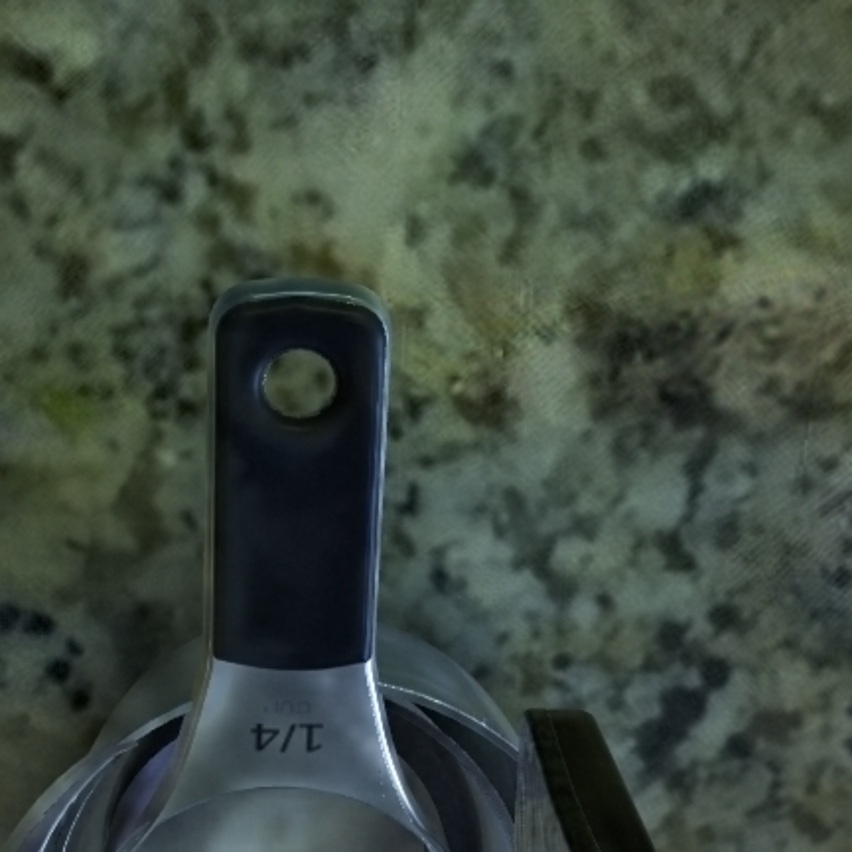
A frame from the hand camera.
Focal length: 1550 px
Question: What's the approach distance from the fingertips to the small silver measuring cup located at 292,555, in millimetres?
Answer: Approximately 59 mm.

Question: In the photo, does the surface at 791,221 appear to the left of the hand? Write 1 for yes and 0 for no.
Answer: 0

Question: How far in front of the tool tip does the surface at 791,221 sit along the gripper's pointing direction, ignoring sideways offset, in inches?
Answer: Approximately 4.6 in.

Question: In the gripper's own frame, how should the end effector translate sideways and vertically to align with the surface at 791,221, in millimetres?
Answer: Right 86 mm and up 39 mm.

